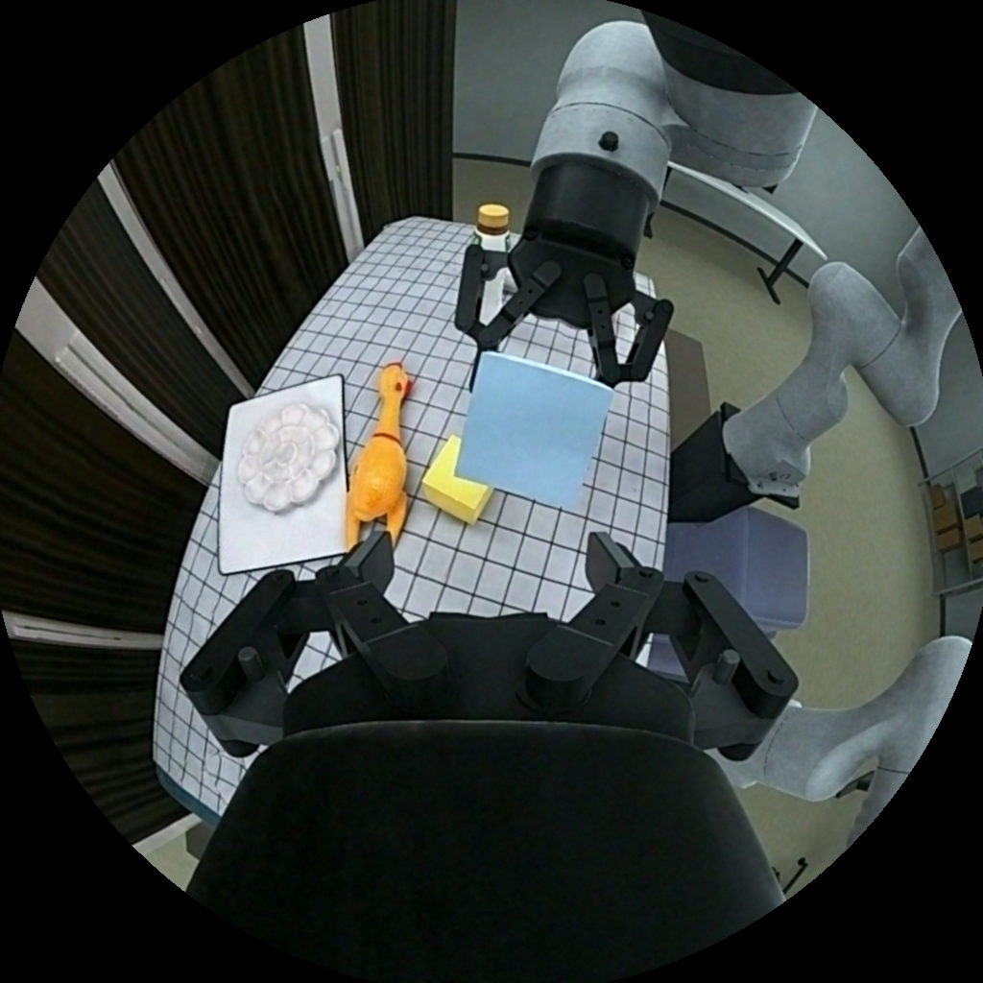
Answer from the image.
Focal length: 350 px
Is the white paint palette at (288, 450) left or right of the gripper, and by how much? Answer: 30.9cm to the left.
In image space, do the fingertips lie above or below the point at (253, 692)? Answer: Above.
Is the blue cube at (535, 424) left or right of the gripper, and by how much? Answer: 2.3cm to the right.
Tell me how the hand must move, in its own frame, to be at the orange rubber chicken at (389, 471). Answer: 12.5cm to the left, 1.9cm down and 26.4cm forward.
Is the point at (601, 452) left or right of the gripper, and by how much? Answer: 16.8cm to the right.
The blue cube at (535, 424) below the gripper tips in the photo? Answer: No.
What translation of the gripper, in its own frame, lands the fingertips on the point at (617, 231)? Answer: 7.1cm to the right, 16.6cm up and 3.8cm forward.
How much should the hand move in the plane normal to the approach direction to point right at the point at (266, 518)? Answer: 32.6cm to the left and 8.5cm down.
